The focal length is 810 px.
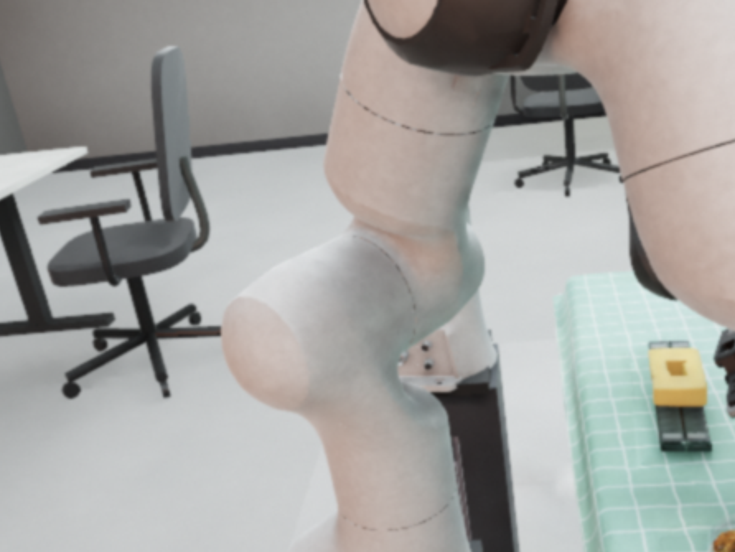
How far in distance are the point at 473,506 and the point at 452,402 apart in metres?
0.190

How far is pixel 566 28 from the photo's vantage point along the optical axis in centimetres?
36.3

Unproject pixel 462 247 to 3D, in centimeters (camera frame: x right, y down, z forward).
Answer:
(7.4, -2.2, 62.5)

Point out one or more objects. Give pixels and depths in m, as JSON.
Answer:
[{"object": "long black slab", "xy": [689, 424], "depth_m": 0.978}, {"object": "yellow sponge", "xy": [673, 364], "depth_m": 1.069}]

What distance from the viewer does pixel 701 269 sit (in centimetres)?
32.3

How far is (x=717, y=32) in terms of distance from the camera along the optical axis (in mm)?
305

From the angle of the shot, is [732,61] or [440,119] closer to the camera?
[732,61]

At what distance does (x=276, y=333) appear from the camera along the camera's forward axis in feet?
1.885

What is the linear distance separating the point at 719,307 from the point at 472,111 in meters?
0.234

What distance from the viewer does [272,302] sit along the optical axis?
58.3 centimetres

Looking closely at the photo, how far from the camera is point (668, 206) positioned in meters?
0.327

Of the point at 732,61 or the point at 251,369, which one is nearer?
the point at 732,61

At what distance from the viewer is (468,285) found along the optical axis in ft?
2.266

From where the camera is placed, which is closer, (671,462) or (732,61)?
(732,61)

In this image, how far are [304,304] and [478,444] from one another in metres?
0.711

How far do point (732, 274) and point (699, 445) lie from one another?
712mm

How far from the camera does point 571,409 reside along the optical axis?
1.162 meters

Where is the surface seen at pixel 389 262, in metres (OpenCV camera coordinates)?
(0.018, -0.010, 0.634)
